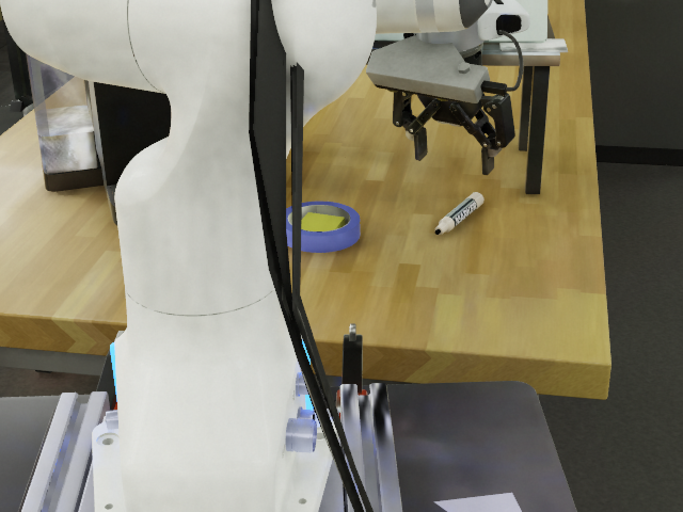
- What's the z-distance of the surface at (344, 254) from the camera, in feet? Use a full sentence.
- In this image, the depth of the surface at (344, 254) is roughly 4.3 feet.
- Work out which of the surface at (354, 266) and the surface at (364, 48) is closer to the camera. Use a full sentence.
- Of the surface at (354, 266) and the surface at (364, 48), nearest the camera position is the surface at (364, 48).
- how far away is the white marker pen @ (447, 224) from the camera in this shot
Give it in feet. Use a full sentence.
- The white marker pen @ (447, 224) is at a depth of 4.4 feet.
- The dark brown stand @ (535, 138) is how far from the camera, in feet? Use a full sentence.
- The z-distance from the camera to the dark brown stand @ (535, 138) is 4.6 feet.
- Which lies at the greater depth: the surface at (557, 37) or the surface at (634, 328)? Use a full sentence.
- Of the surface at (557, 37) and the surface at (634, 328), the camera is farther from the surface at (634, 328).
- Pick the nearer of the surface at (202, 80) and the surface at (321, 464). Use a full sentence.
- Comparing the surface at (202, 80) with the surface at (321, 464), the nearer to the camera is the surface at (202, 80).
